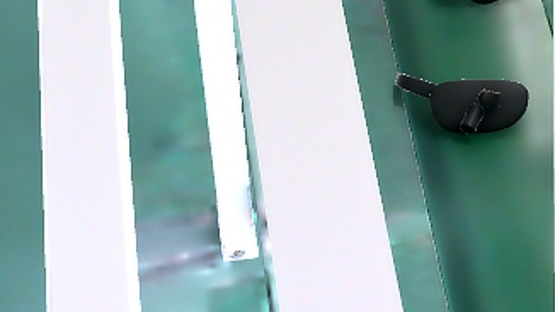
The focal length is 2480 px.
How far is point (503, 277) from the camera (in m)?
2.925
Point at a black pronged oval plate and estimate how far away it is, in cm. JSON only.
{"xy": [484, 109], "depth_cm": 311.9}
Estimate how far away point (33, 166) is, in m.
3.113
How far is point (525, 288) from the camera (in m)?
2.907
